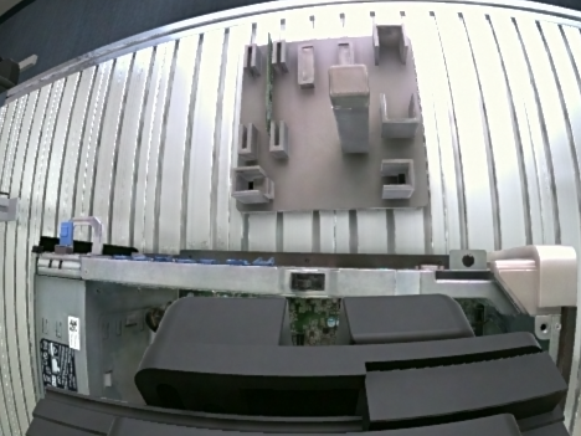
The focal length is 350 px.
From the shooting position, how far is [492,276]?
18.7cm

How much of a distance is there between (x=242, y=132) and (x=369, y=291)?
25.0 centimetres

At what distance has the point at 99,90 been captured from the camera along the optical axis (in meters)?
0.48

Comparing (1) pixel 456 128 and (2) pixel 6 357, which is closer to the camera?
(1) pixel 456 128

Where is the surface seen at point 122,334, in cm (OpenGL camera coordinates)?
(-15.0, -10.1, -27.5)

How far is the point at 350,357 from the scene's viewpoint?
0.04 meters

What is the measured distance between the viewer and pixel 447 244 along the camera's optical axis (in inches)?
13.53

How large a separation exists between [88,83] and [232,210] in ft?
1.18

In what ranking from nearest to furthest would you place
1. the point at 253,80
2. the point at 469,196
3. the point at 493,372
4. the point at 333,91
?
the point at 493,372, the point at 333,91, the point at 469,196, the point at 253,80

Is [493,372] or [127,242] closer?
[493,372]

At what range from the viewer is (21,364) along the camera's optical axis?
0.45 m

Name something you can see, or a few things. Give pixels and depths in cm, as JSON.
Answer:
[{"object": "grey parts holder", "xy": [343, 144], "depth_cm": 34.8}, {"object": "green ram stick", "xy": [268, 61], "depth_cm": 37.9}]

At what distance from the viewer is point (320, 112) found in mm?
386

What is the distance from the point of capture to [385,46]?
38.2 centimetres

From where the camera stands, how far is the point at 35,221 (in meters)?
0.48

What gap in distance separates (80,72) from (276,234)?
1.521 ft

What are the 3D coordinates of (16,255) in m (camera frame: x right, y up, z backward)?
(-0.475, -0.056, -0.477)

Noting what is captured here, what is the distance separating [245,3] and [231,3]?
0.07 metres
